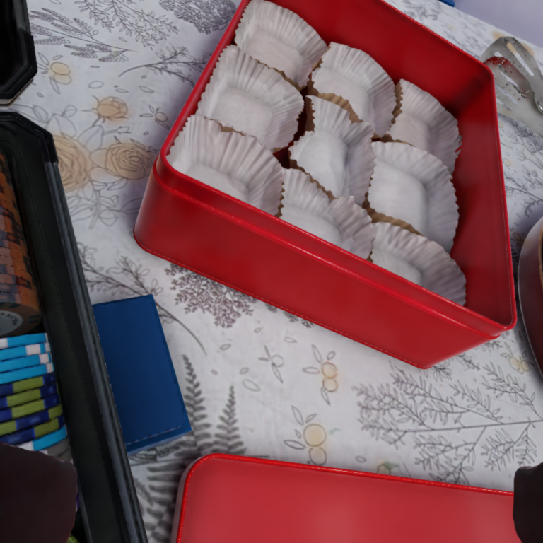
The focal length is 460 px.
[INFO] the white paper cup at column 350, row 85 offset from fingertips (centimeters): right: 6.2, then up: 12.8, then forward: 33.4
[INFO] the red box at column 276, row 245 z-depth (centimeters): 21.4
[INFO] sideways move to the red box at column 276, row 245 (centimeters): left: 0.2
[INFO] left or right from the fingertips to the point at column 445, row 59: right
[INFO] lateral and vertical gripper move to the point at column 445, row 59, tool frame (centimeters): right: 13.6, then up: 14.5
